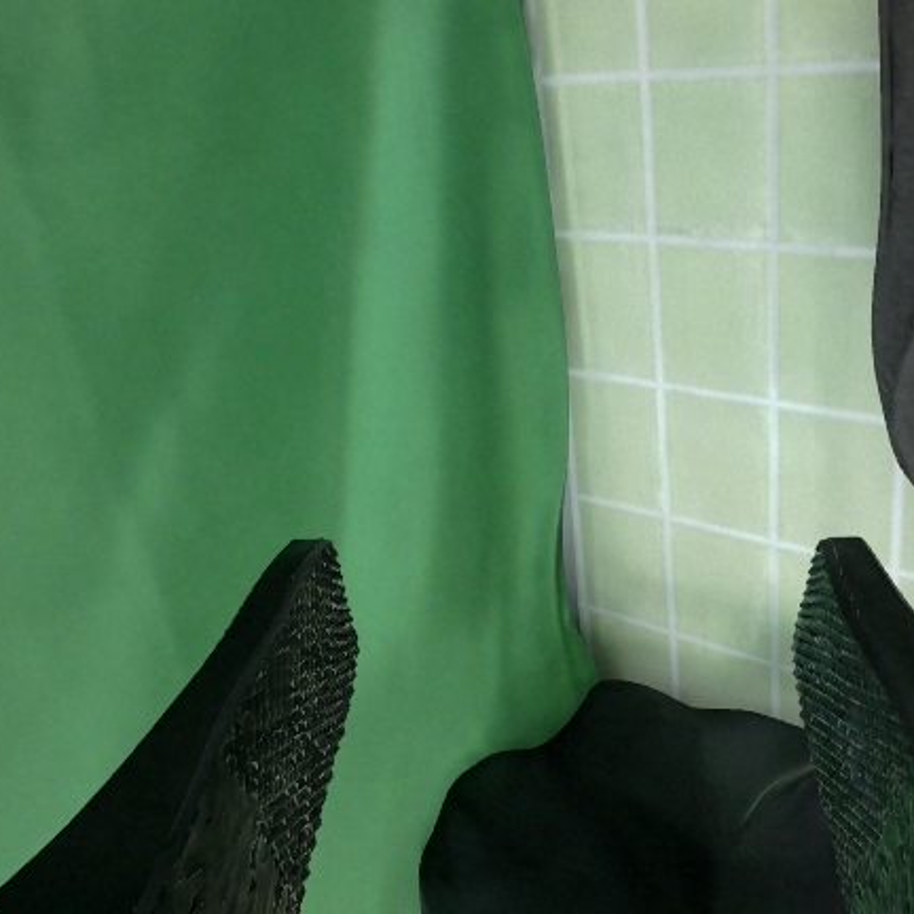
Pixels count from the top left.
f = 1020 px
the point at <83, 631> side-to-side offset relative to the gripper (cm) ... left by 12.0
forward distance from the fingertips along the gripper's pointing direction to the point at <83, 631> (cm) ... 6.6
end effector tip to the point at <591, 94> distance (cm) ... 21.5
